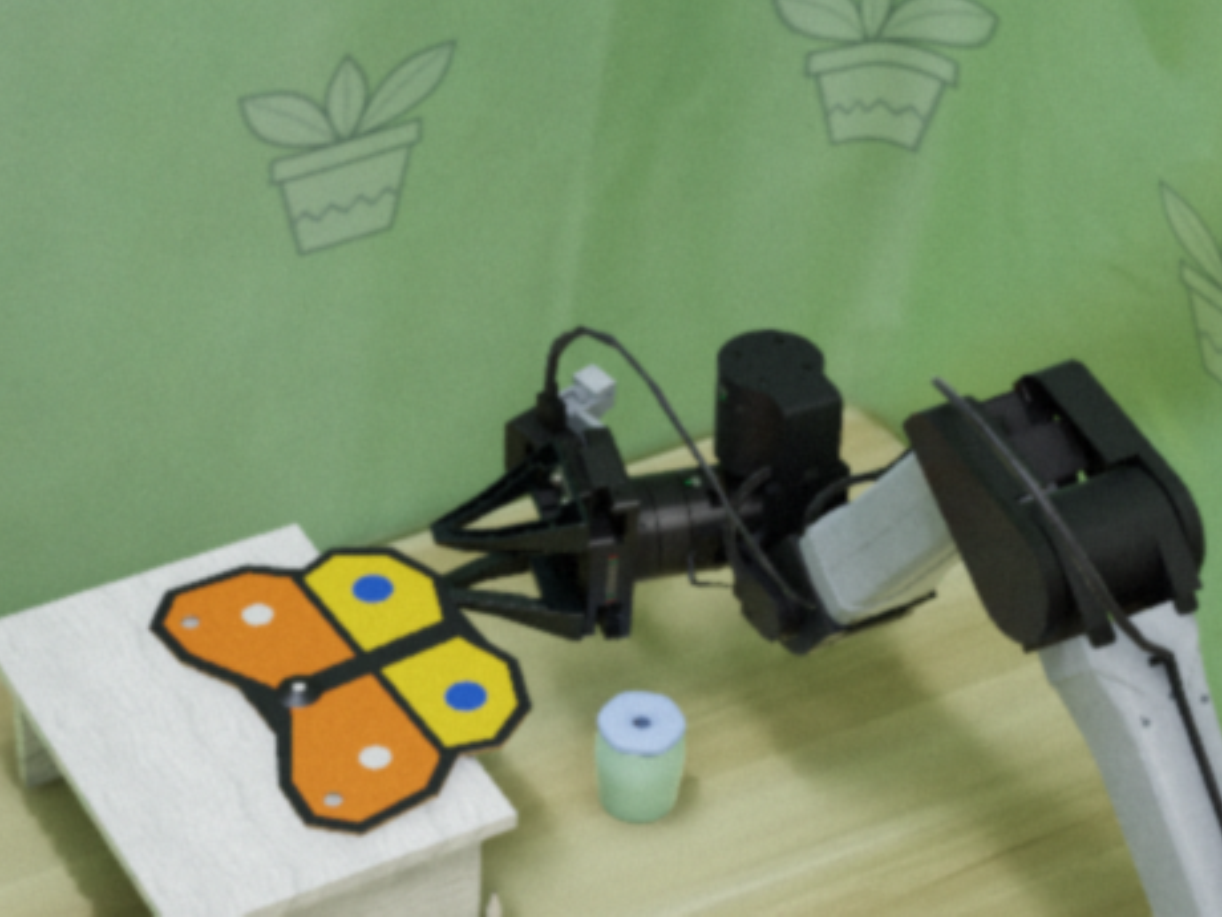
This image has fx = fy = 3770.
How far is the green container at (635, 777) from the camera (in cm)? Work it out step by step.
Real span ≈ 4.5 cm
Endpoints: (595, 776), (680, 779)
Span in pixels = sqrt((680 - 595)^2 + (779 - 776)^2) = 85 px
Distance = focal length * real span / span in pixels = 3770 * 4.5 / 85 = 199.6 cm
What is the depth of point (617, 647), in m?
2.125
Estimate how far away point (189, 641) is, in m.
1.953
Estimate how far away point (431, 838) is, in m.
1.857
